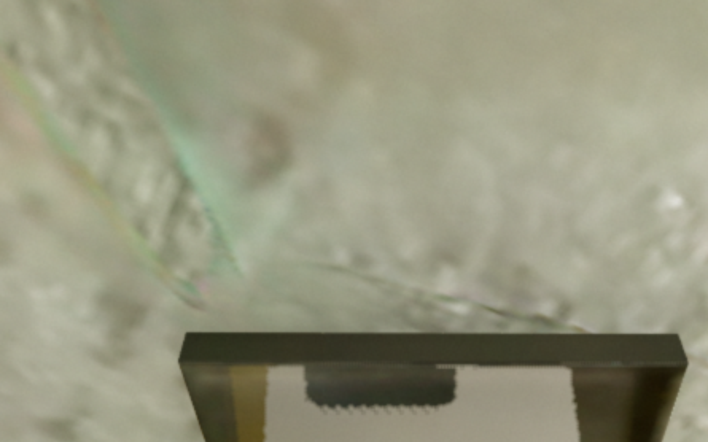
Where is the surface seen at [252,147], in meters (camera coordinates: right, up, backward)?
(-0.015, 0.011, -0.124)

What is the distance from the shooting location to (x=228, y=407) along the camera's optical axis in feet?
0.33

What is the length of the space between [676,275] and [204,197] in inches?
3.02

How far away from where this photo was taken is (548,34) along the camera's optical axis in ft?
0.37

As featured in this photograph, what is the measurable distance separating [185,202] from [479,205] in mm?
46

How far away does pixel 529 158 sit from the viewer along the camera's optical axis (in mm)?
122

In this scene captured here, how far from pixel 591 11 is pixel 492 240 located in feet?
0.13

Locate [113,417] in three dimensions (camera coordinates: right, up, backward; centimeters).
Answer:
(-4.6, -3.7, -15.8)

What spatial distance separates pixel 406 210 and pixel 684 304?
5.0 cm

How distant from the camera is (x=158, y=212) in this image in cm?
13.1

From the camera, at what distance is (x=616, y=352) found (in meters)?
0.10

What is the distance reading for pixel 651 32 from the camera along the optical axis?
0.11 m

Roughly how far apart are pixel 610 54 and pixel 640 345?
0.135 ft

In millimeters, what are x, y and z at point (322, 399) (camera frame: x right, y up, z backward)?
(-4, -22, -99)

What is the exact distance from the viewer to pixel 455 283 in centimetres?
13.5

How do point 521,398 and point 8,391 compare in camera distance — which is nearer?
point 521,398

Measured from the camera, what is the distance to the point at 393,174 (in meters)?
0.12

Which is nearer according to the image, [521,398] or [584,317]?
[521,398]

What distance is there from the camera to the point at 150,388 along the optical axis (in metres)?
0.15
